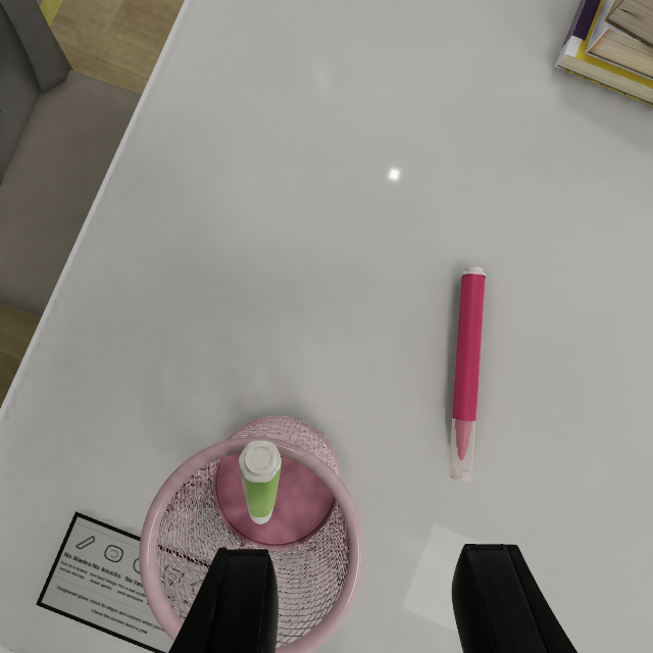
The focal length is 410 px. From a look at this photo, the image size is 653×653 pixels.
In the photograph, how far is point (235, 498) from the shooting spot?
0.251 metres

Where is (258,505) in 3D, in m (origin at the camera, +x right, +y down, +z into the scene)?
(-0.029, 0.078, 0.179)

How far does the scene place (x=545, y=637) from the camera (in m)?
0.080

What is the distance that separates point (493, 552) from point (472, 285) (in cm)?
18.4

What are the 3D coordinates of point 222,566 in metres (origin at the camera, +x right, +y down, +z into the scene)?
(-0.023, 0.054, 0.093)

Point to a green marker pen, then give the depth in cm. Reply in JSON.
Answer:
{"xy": [256, 476], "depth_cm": 13.7}

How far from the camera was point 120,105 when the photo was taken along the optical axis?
1.867ft

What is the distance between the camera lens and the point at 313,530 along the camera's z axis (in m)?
0.250

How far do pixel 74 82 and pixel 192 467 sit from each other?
25.20 inches

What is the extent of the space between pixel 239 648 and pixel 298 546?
0.585 ft

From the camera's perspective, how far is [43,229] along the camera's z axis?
1.817ft

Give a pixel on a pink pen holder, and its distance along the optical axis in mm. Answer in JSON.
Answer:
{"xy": [308, 508], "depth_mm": 252}

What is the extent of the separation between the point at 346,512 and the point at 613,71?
0.316m

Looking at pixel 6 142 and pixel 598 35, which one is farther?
pixel 6 142

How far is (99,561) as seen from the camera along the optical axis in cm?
25.0

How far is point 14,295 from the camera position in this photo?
550 millimetres

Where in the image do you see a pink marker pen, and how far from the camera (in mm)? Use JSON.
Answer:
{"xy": [470, 279], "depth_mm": 255}

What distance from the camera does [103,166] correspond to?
56.2 cm

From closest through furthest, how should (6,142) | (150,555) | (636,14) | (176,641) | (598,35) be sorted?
(176,641) → (150,555) → (636,14) → (598,35) → (6,142)

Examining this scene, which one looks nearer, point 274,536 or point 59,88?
point 274,536

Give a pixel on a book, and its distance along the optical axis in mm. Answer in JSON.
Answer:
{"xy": [637, 84], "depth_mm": 270}
